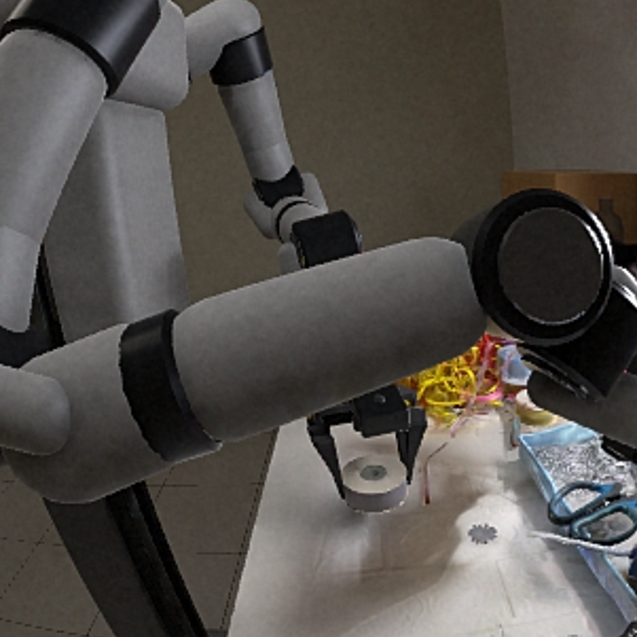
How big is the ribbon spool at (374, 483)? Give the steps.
Real size ≈ 6.1 cm
Edge pixels: (345, 486), (406, 481)
Size in pixels = √((406 - 345)² + (486 - 481)²) = 61 px
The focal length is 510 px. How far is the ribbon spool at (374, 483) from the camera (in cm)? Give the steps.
Depth = focal length · real size / size in pixels = 510 · 6.1 / 61 = 51.0 cm
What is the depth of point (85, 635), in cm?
109.7
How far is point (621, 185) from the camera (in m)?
1.042
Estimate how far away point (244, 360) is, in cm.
18.0
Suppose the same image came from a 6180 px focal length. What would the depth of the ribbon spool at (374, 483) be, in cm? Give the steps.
Depth = focal length · real size / size in pixels = 6180 · 6.1 / 61 = 618.0 cm
